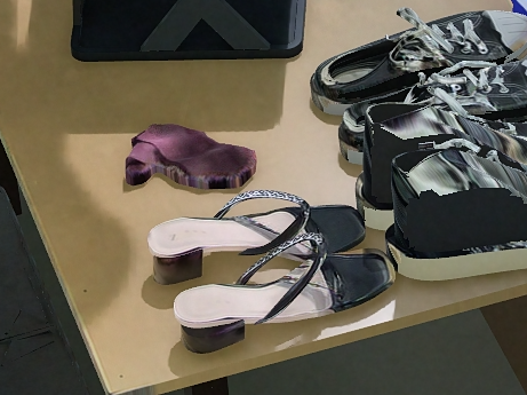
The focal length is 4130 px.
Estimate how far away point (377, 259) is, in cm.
441.9
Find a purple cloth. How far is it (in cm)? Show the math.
Position in the image: (197, 155)
Endpoints: (130, 153), (257, 161)
Span in the image = √((257 − 130)² + (161 − 153)²) = 127 px
Physical span ≈ 14.0 cm
Depth = focal length × physical span ÷ span in the image = 4130 × 14.0 ÷ 127 = 455.3 cm
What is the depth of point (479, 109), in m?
4.55
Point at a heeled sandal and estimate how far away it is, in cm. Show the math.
Position in the image: (167, 242)
Endpoints: (148, 249), (356, 210)
Span in the image = √((356 − 148)² + (249 − 210)²) = 212 px
Physical span ≈ 23.5 cm
Depth = focal length × physical span ÷ span in the image = 4130 × 23.5 ÷ 212 = 457.8 cm
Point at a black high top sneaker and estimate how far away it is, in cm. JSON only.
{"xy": [437, 195], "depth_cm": 435.4}
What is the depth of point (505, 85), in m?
4.58
